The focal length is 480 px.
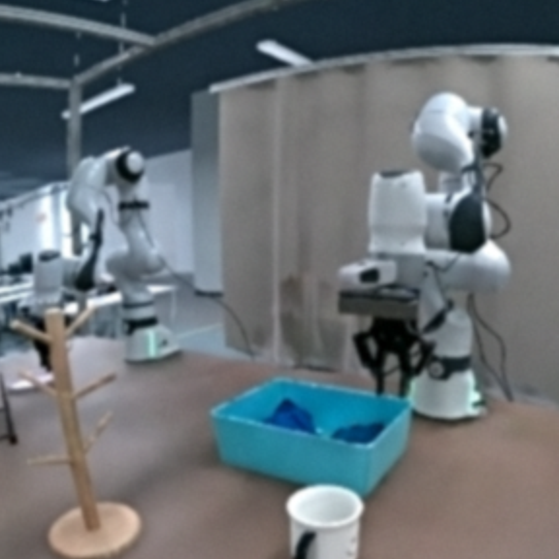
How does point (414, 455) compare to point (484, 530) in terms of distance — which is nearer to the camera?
point (484, 530)

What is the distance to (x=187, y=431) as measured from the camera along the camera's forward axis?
1014 mm

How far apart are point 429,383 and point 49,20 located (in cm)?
159.4

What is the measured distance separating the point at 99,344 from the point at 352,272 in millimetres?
1575

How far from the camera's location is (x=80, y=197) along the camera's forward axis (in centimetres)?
138.3

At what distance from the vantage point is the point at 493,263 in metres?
0.946

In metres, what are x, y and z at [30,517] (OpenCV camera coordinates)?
(-0.432, 0.365, 0.667)

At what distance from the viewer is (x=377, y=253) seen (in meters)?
0.715

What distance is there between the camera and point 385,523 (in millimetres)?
636

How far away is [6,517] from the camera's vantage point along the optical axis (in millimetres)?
664

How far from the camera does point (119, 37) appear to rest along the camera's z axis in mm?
1597

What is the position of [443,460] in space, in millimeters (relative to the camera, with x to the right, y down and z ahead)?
(312, 334, 829)

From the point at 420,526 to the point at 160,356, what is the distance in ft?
3.848

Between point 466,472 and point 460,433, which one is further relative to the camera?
point 460,433

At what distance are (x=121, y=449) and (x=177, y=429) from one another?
5.64 inches

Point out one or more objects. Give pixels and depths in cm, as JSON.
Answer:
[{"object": "white mug", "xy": [325, 532], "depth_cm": 51.0}, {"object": "cyan box", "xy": [356, 466], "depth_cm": 70.5}, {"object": "wooden mug stand", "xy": [76, 532], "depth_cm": 60.7}]

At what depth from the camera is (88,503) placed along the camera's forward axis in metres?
0.608

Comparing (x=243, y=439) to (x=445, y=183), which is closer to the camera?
(x=243, y=439)
